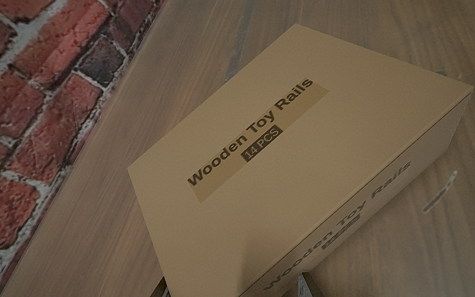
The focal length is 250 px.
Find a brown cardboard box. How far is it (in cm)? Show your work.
Location: (233, 184)
Endpoints: (161, 268), (402, 61)
Apparent span = √((402 − 161)² + (268 − 61)²) = 318 px
True span ≈ 20.1 cm
Distance from the camera = focal length × true span / apparent span = 250 × 20.1 / 318 = 15.8 cm
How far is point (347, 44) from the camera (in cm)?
18.5
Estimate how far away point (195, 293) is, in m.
0.138
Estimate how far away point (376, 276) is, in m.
0.163
